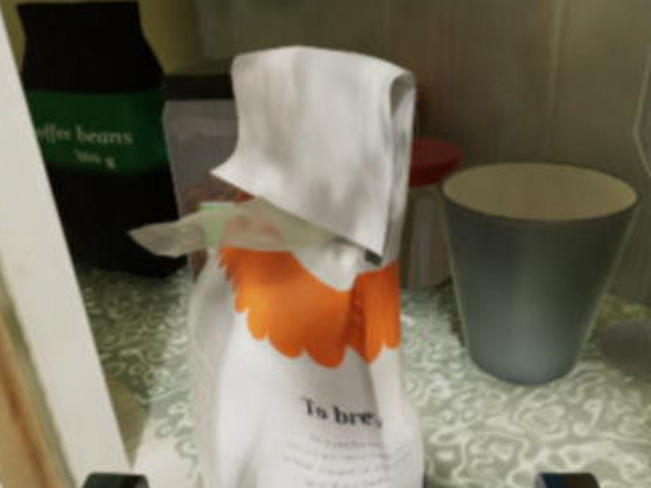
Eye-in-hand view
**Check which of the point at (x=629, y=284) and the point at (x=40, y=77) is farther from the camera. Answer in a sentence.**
Of the point at (x=629, y=284) and the point at (x=40, y=77), the one with the larger depth is the point at (x=40, y=77).

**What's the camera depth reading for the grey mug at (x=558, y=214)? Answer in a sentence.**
The camera is separated from the grey mug at (x=558, y=214) by 13 inches.

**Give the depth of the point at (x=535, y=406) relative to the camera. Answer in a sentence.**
The distance from the camera to the point at (x=535, y=406) is 12 inches.

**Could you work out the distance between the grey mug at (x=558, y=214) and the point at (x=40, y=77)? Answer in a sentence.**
The 3D distance between the grey mug at (x=558, y=214) and the point at (x=40, y=77) comes to 14 inches.

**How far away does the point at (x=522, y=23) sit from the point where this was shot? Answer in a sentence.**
The depth of the point at (x=522, y=23) is 16 inches.

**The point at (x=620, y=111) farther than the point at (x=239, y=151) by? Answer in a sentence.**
With the point at (x=239, y=151) set to zero depth, the point at (x=620, y=111) sits at 6 inches.

